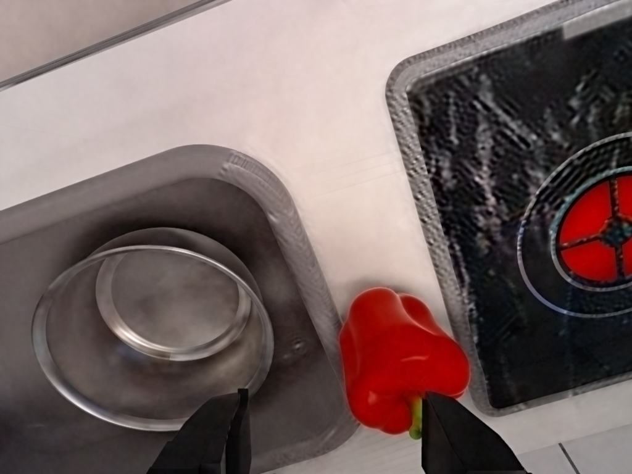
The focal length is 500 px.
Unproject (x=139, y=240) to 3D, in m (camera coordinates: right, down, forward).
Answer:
(-0.086, 0.002, 0.242)

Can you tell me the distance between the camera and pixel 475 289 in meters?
0.233

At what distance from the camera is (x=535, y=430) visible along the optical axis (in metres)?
0.277

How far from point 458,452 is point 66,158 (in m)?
0.181

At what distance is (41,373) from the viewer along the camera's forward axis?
31.4 centimetres

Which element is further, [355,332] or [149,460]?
[149,460]

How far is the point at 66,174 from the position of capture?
20.6cm

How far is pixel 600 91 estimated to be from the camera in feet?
0.646

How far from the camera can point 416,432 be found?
169 mm

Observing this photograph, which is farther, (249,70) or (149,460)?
(149,460)

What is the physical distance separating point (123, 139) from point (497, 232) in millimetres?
164

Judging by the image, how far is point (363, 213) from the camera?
0.219m

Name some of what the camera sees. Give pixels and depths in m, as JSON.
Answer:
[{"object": "red capsicum", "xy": [383, 393], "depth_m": 0.192}, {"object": "silver pot", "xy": [170, 331], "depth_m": 0.304}]

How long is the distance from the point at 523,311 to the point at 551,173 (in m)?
0.069

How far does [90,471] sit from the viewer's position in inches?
11.95

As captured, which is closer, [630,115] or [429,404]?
[429,404]

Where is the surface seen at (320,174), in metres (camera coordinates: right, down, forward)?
(0.002, -0.026, 0.211)
